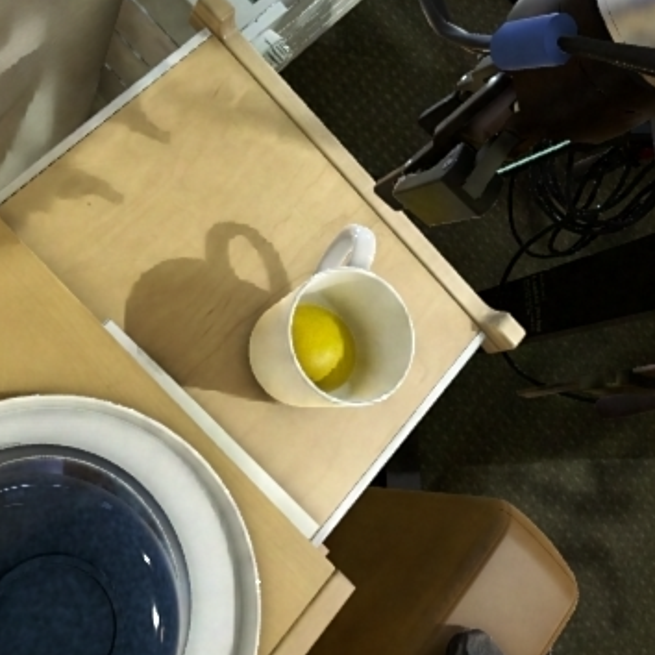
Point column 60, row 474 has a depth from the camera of 39.8 cm.
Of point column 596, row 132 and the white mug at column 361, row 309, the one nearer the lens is point column 596, row 132.
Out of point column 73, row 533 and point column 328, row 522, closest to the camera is point column 73, row 533.
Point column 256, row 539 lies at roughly 49.8 cm from the camera.
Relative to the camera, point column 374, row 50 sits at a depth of 152.0 cm.
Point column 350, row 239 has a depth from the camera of 53.4 cm.
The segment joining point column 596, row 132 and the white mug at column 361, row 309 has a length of 23.8 cm.
